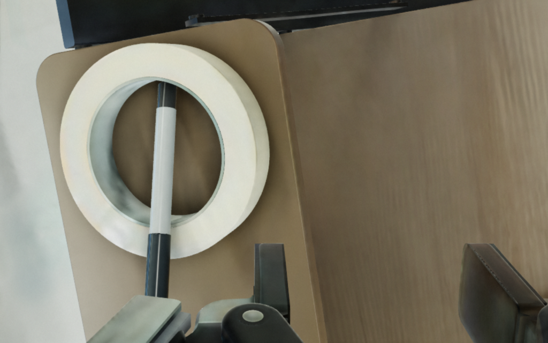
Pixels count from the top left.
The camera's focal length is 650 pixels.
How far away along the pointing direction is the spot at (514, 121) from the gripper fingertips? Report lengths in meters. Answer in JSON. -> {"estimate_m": 0.266}
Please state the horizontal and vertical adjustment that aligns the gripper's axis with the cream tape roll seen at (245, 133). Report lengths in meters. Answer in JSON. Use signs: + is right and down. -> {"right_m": -0.036, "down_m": -0.002}
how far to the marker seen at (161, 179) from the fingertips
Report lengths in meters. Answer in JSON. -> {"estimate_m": 0.187}
